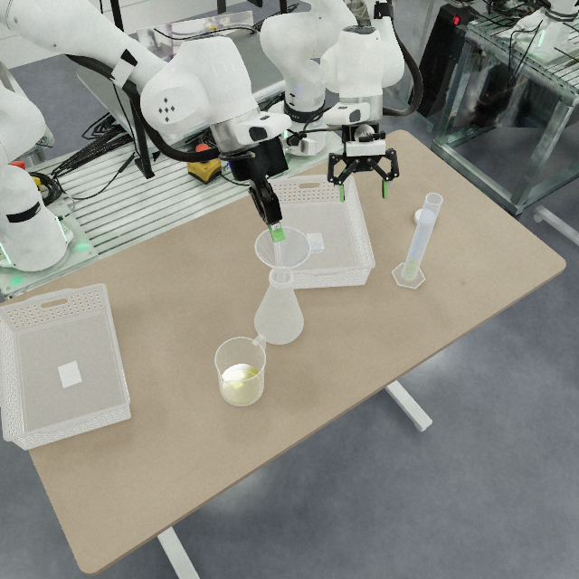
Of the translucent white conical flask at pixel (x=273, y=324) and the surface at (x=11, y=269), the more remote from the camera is the surface at (x=11, y=269).
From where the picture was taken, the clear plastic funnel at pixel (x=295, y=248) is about 1.043 meters away.
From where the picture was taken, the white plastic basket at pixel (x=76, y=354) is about 1.144 meters away.
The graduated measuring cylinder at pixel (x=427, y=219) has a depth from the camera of 1.134 meters.
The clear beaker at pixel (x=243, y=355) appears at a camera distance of 1.103 meters.
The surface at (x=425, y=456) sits 1.981 meters from the camera.
